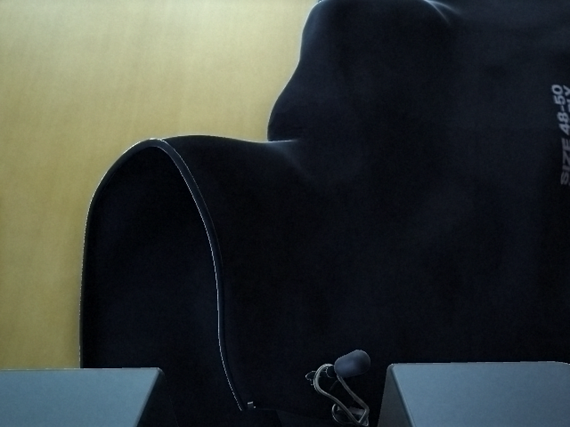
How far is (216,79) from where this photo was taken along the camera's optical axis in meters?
0.28

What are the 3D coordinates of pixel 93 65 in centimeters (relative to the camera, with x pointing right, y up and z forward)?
(-10.7, 8.3, 28.4)

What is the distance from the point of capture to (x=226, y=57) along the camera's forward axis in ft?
0.94

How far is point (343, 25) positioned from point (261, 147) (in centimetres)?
7.7

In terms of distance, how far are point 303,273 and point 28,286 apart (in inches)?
5.01

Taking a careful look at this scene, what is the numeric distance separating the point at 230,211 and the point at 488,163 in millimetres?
117

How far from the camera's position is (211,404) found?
0.20 m

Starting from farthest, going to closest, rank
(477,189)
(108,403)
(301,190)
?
(477,189), (301,190), (108,403)

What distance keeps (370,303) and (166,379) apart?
87 millimetres

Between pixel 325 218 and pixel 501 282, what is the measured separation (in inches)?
3.02

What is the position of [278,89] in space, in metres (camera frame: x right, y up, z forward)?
(-0.004, 0.068, 0.277)

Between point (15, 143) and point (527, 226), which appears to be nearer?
point (527, 226)

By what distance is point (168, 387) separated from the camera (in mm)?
203

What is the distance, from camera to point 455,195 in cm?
21.3

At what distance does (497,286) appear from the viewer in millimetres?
203

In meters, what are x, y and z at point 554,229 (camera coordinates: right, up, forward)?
(0.112, -0.007, 0.212)

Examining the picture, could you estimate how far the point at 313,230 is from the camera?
19.0 cm

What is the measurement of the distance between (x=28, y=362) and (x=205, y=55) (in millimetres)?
180

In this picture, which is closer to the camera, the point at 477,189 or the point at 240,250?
the point at 240,250

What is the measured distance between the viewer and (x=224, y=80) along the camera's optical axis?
0.28m

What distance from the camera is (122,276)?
215 millimetres

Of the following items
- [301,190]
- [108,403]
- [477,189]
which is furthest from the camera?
[477,189]

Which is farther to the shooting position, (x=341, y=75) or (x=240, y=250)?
(x=341, y=75)
